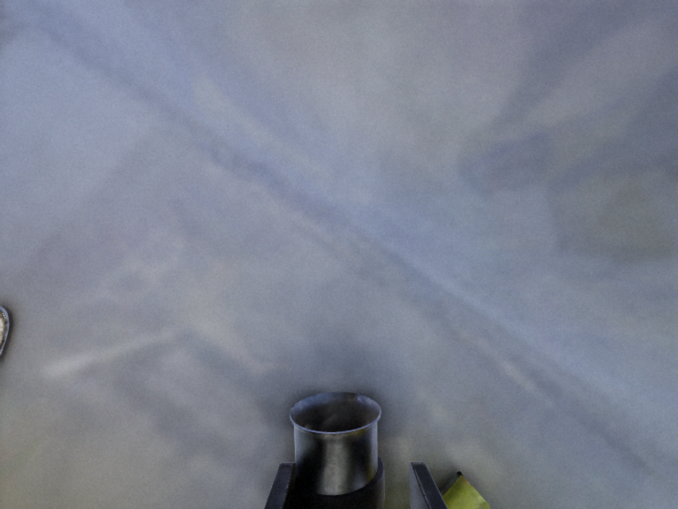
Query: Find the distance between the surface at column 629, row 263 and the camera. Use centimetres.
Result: 7.4 cm
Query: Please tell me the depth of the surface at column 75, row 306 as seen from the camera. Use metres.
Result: 0.148 m
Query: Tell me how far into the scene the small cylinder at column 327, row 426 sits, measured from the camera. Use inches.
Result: 5.6 in
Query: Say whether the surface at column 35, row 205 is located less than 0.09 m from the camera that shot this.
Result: nope
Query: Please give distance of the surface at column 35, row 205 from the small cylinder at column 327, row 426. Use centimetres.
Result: 20.3 cm
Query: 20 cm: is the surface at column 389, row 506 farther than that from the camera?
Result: nope
